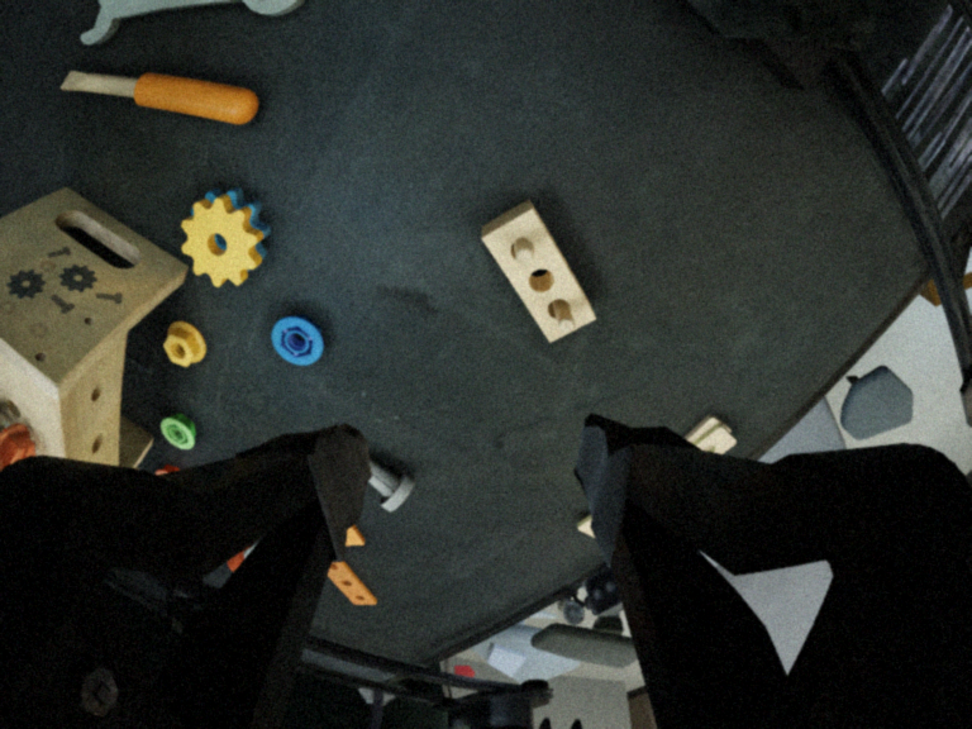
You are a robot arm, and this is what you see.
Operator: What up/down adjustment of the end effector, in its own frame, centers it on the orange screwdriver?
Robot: Roughly 0.141 metres up.
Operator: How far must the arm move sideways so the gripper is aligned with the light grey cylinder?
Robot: Best guess: 0.073 metres to the left.
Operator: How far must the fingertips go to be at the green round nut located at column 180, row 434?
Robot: Looks like 0.331 metres.
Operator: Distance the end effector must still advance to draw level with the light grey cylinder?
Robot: Roughly 0.197 metres ahead of the tips.
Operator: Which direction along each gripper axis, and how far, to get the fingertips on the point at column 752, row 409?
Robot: It's 0.208 metres to the right, 0.055 metres down and 0.196 metres forward.
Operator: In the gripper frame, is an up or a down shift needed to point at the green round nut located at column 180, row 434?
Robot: Move down.
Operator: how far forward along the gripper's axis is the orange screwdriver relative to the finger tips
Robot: Roughly 0.094 metres ahead of the tips.
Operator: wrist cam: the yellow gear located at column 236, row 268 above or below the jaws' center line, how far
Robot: Go 0.047 metres up.
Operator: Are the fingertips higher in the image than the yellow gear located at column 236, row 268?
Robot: No.
